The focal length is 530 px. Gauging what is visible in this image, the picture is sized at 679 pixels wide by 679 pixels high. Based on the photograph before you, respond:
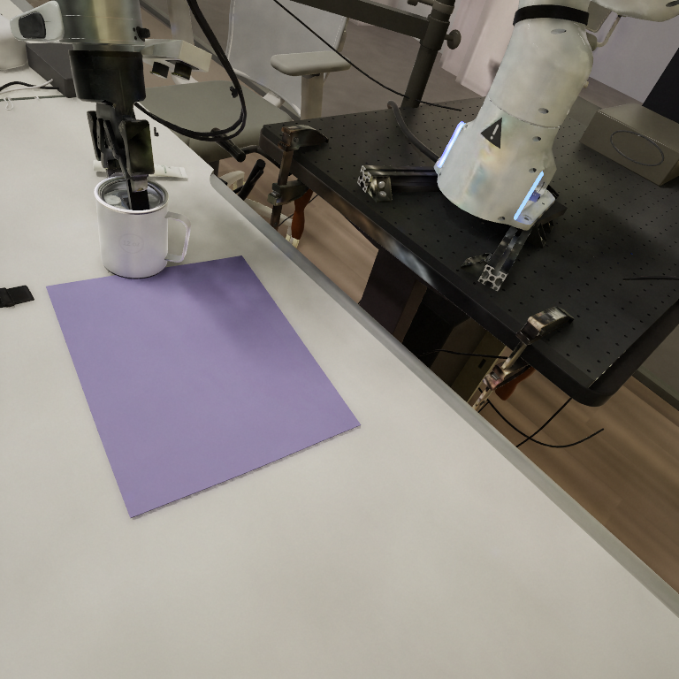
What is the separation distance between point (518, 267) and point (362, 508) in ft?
1.407

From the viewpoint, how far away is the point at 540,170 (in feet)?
2.407

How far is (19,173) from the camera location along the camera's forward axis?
2.590ft

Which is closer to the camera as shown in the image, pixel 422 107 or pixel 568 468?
pixel 422 107

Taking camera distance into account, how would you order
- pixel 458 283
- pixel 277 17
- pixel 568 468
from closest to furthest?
1. pixel 458 283
2. pixel 568 468
3. pixel 277 17

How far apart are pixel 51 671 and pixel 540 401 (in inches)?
65.86

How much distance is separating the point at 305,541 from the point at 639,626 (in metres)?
0.344

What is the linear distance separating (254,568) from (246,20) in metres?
1.847

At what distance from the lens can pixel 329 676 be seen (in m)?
0.425

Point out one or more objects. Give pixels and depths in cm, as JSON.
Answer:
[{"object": "white mug", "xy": [136, 257], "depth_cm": 66.4}, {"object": "purple sheet", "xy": [216, 339], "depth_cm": 64.8}]

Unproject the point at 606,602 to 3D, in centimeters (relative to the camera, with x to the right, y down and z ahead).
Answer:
(27.0, 26.6, 53.2)

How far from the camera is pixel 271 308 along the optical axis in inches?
28.02

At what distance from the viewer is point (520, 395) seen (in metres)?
1.792

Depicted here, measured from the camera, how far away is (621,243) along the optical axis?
35.76 inches

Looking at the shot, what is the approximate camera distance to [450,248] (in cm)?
75.3

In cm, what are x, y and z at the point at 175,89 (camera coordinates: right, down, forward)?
(-52.8, -80.4, 169.2)

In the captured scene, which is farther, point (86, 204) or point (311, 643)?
point (86, 204)

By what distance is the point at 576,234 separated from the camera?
2.915 ft
